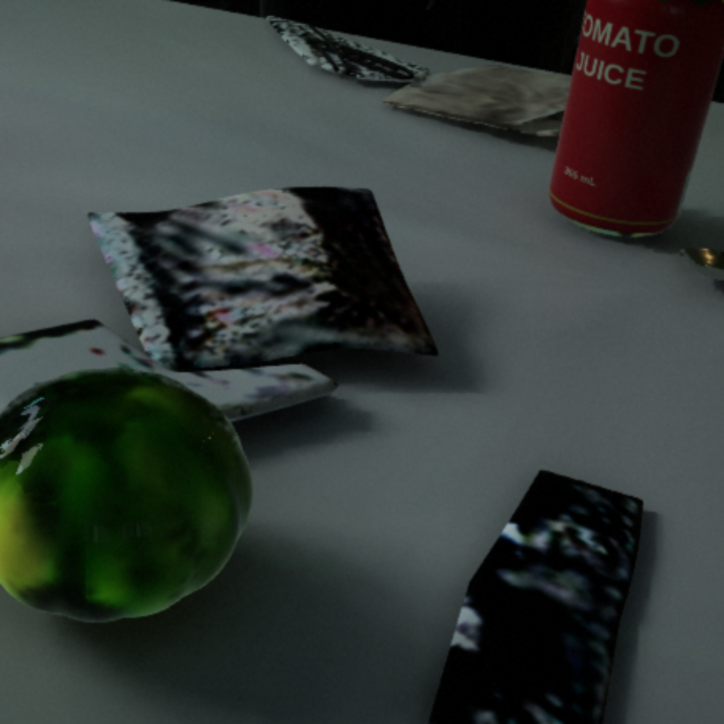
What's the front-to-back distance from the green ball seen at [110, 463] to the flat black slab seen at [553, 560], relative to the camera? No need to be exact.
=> About 0.05 metres
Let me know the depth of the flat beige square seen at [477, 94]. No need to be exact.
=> About 0.66 metres
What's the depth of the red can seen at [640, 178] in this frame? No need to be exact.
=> About 0.47 metres
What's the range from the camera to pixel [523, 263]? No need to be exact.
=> About 0.45 metres
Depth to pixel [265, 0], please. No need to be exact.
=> About 1.07 metres
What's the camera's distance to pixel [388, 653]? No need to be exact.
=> About 0.24 metres
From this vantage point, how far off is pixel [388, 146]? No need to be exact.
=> About 0.58 metres
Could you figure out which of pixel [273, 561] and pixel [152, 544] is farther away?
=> Pixel [273, 561]
